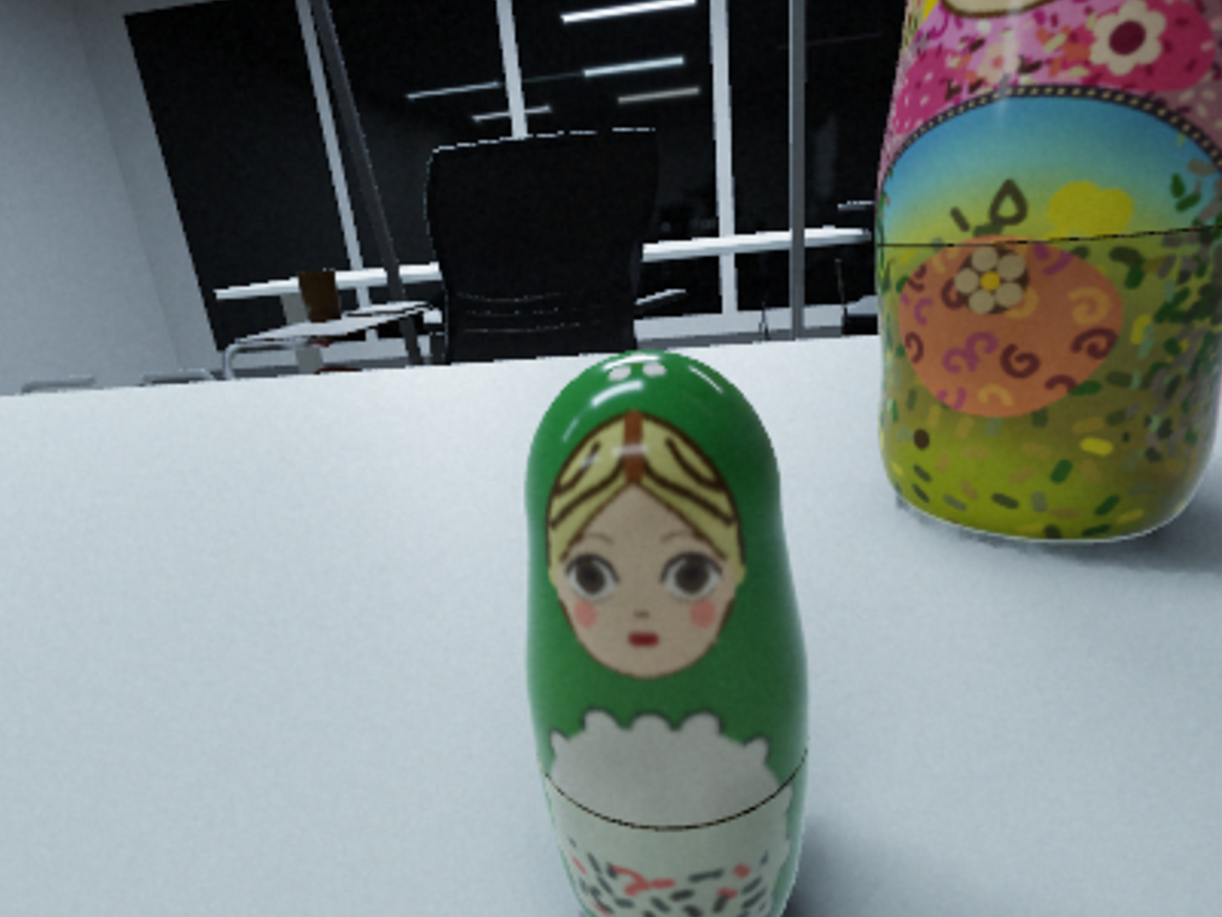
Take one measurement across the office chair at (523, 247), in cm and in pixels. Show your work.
Actual size ≈ 43.2 cm
Edges: (432, 254), (645, 239)
Size in the image = √((645 − 432)² + (254 − 239)²) = 214 px
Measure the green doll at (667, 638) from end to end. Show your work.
Actual size ≈ 4.4 cm
Edges: (667, 350), (667, 824)
Size in the image = 824 − 350 = 474 px
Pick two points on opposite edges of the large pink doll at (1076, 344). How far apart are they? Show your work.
Actual size ≈ 6.7 cm
Edges: (1069, 237), (1090, 541)
Size in the image = √((1090 − 1069)² + (541 − 237)²) = 305 px
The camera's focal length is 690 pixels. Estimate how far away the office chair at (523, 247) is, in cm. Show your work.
Distance = focal length × actual size ÷ size in the image = 690 × 43.2 ÷ 214 = 139.3 cm
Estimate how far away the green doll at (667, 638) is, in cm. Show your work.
Distance = focal length × actual size ÷ size in the image = 690 × 4.4 ÷ 474 = 6.4 cm
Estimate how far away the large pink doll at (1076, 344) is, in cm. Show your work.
Distance = focal length × actual size ÷ size in the image = 690 × 6.7 ÷ 305 = 15.2 cm
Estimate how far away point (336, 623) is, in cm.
15.5
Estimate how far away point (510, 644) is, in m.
0.141
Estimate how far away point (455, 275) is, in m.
1.432
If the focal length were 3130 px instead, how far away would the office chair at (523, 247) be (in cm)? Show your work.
Distance = focal length × actual size ÷ size in the image = 3130 × 43.2 ÷ 214 = 631.9 cm
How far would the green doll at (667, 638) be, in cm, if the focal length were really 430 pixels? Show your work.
Distance = focal length × actual size ÷ size in the image = 430 × 4.4 ÷ 474 = 4.0 cm
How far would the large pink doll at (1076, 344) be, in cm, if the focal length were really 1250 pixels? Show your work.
Distance = focal length × actual size ÷ size in the image = 1250 × 6.7 ÷ 305 = 27.5 cm
